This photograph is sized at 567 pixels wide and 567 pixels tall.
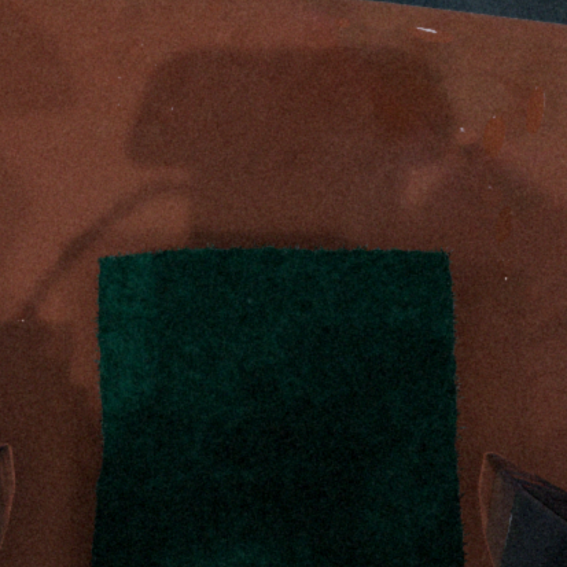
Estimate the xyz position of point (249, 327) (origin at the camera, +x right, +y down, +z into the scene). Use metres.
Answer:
(-0.007, 0.008, 0.108)

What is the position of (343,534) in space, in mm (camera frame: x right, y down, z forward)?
(11, 46, 100)

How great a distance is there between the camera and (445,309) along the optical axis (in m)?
0.111

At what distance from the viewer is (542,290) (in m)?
0.142

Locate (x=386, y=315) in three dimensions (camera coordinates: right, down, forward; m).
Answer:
(0.019, 0.006, 0.110)

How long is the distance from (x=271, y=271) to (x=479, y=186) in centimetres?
6.7

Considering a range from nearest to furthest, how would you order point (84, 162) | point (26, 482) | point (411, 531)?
point (411, 531) → point (26, 482) → point (84, 162)

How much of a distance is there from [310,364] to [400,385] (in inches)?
0.67

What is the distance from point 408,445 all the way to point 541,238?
0.071 m

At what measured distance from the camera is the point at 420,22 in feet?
0.526

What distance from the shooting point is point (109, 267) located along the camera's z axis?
0.356 ft

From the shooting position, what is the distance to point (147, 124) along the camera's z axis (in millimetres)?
150

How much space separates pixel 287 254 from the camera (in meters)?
0.111

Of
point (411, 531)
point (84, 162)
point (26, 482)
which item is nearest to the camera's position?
point (411, 531)

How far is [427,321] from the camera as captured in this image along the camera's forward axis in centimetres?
11.0

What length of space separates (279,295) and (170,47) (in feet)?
0.277

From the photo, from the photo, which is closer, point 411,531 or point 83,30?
point 411,531

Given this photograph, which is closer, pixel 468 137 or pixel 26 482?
pixel 26 482

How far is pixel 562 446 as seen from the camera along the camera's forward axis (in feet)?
0.434

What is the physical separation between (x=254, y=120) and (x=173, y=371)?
0.075 meters

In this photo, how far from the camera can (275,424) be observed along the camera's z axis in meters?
0.104
